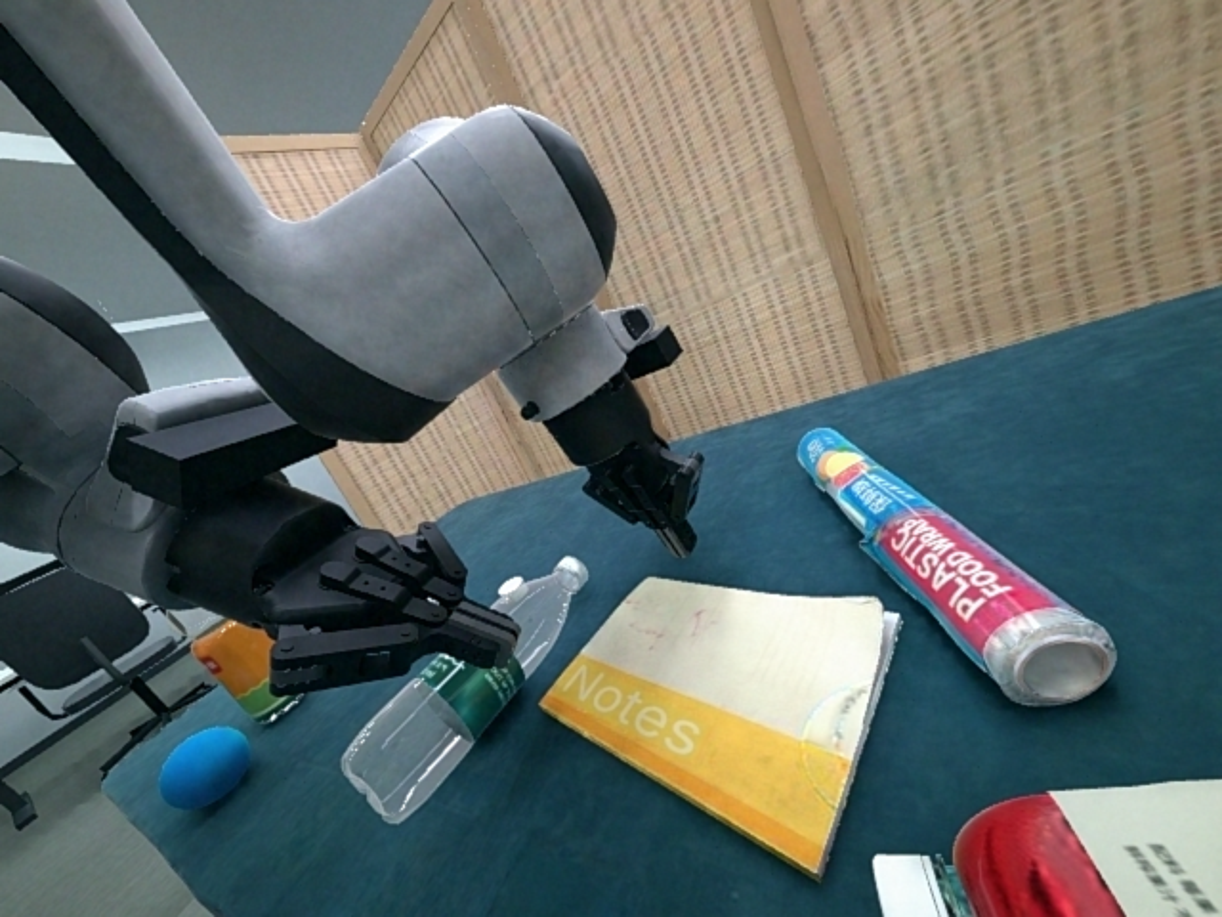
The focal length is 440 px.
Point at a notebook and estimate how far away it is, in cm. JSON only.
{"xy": [812, 671], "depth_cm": 25.2}
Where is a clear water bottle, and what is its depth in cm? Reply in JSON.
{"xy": [436, 698], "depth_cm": 30.9}
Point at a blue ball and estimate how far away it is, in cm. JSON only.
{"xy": [212, 751], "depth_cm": 40.6}
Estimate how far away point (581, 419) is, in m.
0.307
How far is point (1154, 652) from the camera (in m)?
0.195
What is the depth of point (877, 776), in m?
0.200
